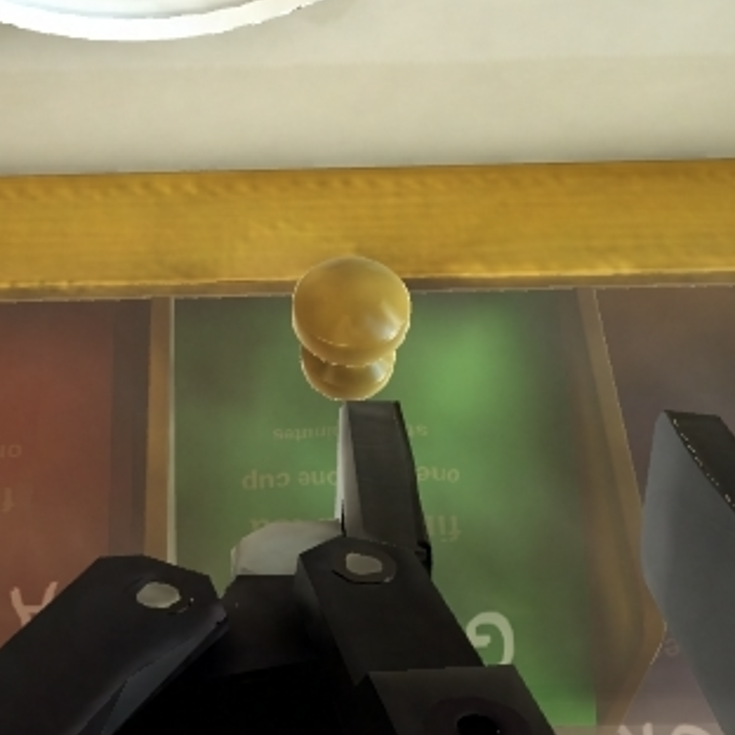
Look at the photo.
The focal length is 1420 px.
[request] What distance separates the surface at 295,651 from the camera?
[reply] Somewhere near 125 millimeters.
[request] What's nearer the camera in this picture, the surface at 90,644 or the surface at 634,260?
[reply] The surface at 90,644 is closer to the camera.
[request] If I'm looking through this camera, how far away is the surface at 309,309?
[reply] Approximately 196 millimeters.
